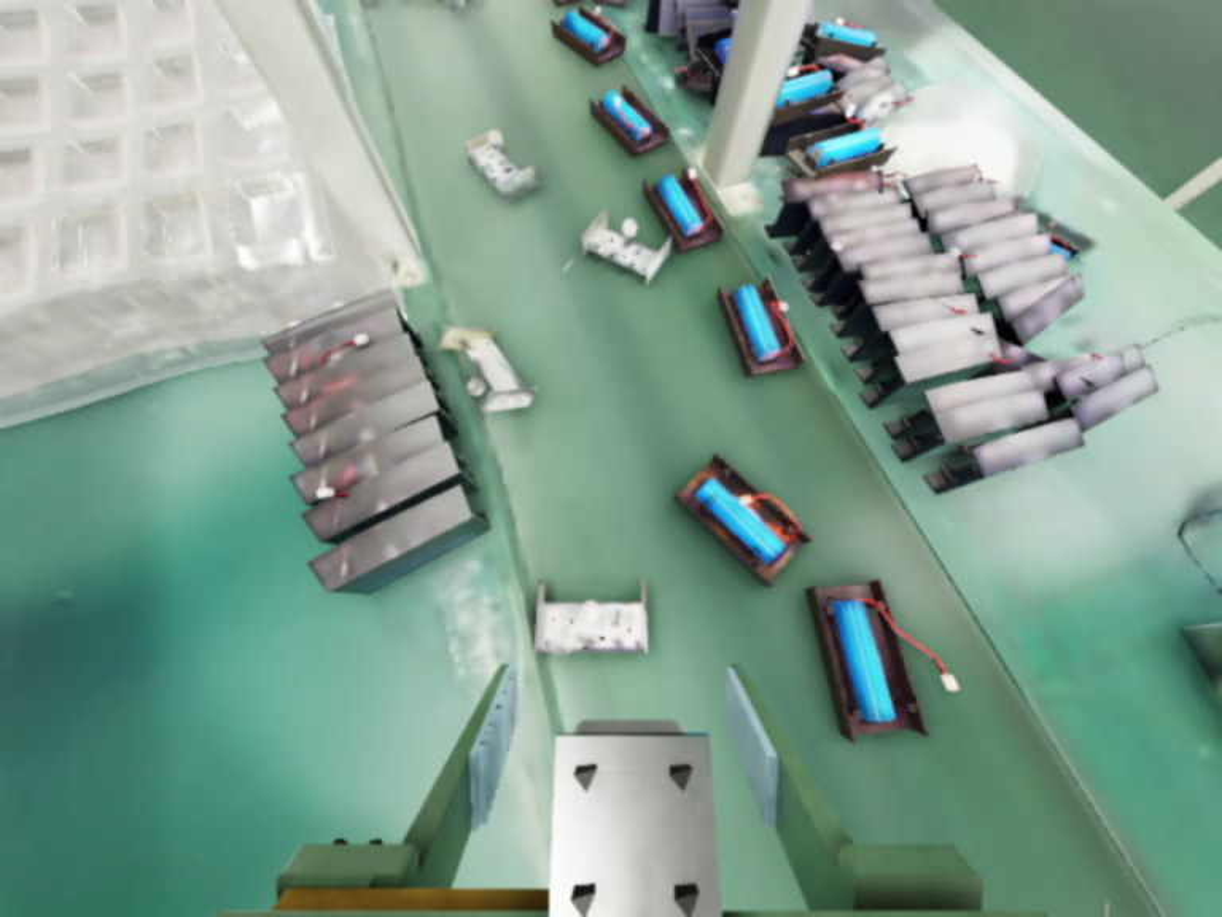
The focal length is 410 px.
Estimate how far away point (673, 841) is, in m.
0.07
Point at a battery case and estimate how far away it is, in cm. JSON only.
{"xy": [855, 671], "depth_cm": 25.0}
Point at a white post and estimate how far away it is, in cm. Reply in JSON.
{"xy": [282, 27], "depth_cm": 21.7}
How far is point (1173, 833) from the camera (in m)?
0.23
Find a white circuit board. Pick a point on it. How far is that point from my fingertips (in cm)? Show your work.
Where the fingertips would meet: at (620, 693), depth ≈ 16.8 cm
White circuit board: at (586, 618), depth ≈ 24.5 cm
Forward = object depth - fingertip depth = 24.5 - 16.8 = 7.7 cm
Right of the fingertips ≈ -1.9 cm
Down from the fingertips ≈ -0.1 cm
Total distance = √(forward² + right² + down²) = √(7.7² + (-1.9)² + (-0.1)²) = 7.9 cm
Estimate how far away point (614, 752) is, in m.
0.07
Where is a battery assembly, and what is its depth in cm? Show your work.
Pixel: (855, 152)
Edge pixels: (800, 172), (877, 129)
Size in pixels = √((877 - 800)² + (172 - 129)²) = 88 px
Actual size ≈ 7.7 cm
Depth = focal length · actual size / size in pixels = 410 · 7.7 / 88 = 35.9 cm
